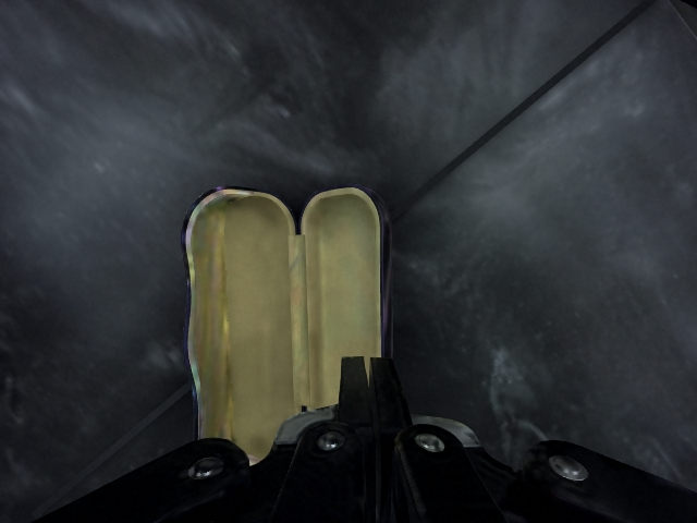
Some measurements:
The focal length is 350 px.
### I need to know which is nearer the camera, the spot at pixel [658, 466] or the spot at pixel [209, 288].
the spot at pixel [209, 288]

### For this image, is the spot at pixel [153, 2] less than 100mm away from the camera? Yes or no?
no

### Find the depth of the spot at pixel [482, 118].
204mm

### What is the depth value of the spot at pixel [490, 36]?
200mm

### Depth reading at the spot at pixel [479, 166]?
206mm

### How far from the camera would you say the spot at pixel [274, 36] is?
201mm

### I'm wondering how far the spot at pixel [482, 118] is from the spot at pixel [153, 2].
202mm

